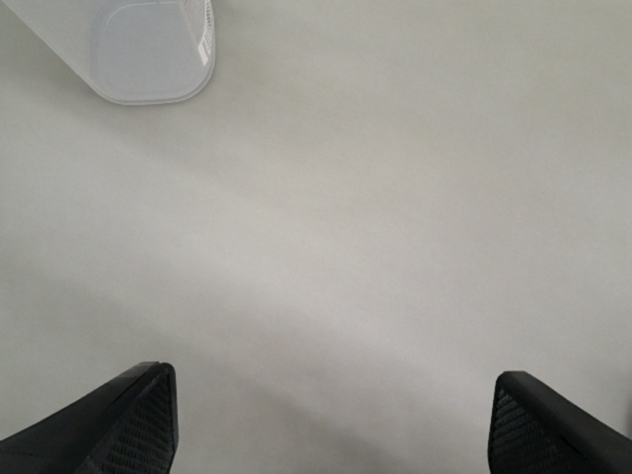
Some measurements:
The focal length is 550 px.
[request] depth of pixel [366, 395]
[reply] Around 231mm.
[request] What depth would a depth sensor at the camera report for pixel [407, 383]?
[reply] Around 231mm.
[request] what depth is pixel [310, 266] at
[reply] Around 242mm.
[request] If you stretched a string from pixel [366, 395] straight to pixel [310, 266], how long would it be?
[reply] Around 60mm.
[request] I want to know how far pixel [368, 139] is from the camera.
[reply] Around 252mm.
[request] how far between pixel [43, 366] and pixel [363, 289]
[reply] Around 141mm.
